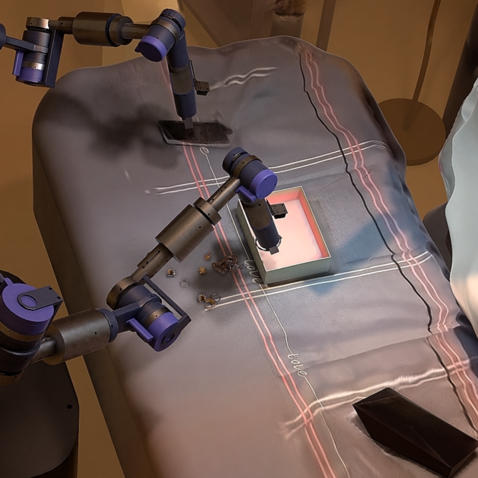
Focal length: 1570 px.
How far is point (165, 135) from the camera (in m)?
3.65
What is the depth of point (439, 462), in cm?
313.6
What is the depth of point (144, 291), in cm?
302.7
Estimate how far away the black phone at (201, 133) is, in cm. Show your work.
Physical size ≈ 15.3 cm
Edges: (161, 130), (226, 136)
Apparent size = √((226 - 161)² + (136 - 130)²) = 65 px
Distance from the camera = focal length × physical size / apparent size = 1570 × 15.3 / 65 = 369.6 cm
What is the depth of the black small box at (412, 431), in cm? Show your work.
Physical size ≈ 24.1 cm
Edges: (360, 400), (463, 462)
Apparent size = √((463 - 360)² + (462 - 400)²) = 120 px
Distance from the camera = focal length × physical size / apparent size = 1570 × 24.1 / 120 = 315.3 cm
